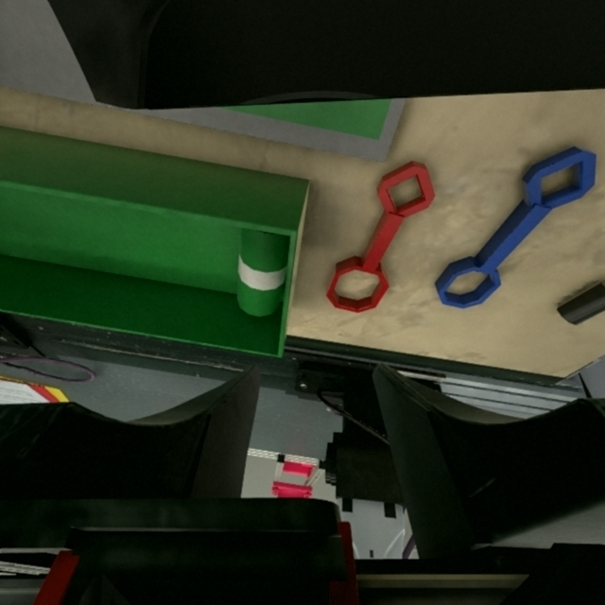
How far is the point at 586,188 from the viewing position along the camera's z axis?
0.170m

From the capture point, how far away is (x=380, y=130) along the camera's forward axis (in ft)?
0.531

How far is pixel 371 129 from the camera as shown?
16.2 cm

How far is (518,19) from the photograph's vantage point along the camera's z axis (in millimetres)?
14

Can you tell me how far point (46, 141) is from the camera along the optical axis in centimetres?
18.5

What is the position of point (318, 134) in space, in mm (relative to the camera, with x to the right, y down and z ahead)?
(10, -104, 167)

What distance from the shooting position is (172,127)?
18.3 cm

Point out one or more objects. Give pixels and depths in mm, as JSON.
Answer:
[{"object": "blue ring connector", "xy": [509, 229], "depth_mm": 197}, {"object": "red ring connector", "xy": [391, 226], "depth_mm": 201}]

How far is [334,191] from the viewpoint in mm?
202

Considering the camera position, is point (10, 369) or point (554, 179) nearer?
point (554, 179)

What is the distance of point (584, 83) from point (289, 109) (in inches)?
7.07

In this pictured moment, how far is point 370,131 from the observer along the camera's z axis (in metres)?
0.163

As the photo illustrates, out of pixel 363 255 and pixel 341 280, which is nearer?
pixel 363 255

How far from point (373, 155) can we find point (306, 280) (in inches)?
5.07

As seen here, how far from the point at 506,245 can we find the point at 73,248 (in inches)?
15.30

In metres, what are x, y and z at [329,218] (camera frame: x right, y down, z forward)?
(0.022, -0.068, 0.219)

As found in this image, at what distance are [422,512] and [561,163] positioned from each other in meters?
0.206

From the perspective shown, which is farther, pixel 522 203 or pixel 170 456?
pixel 522 203
